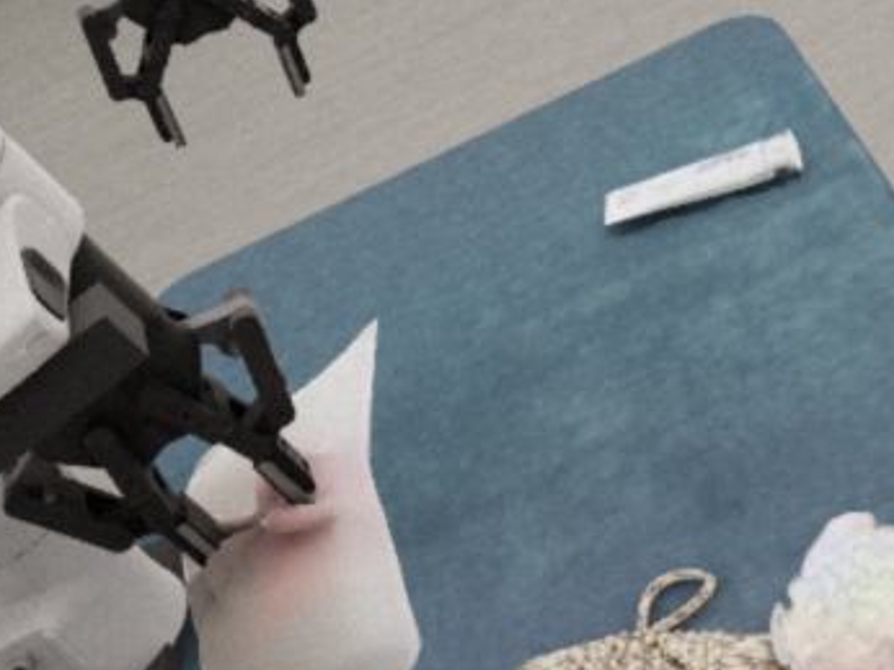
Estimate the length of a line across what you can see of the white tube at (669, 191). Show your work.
Real size ≈ 15.5 cm
Opposite edges: (604, 213), (767, 159)
Apparent size = √((767 − 604)² + (213 − 159)²) = 172 px
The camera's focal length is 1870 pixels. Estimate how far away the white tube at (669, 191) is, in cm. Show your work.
Depth = focal length × real size / apparent size = 1870 × 15.5 / 172 = 168.5 cm
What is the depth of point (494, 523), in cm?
139.2
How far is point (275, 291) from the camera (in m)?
1.79
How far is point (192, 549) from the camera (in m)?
0.82
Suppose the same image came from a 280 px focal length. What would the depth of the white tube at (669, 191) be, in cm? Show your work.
Depth = focal length × real size / apparent size = 280 × 15.5 / 172 = 25.2 cm
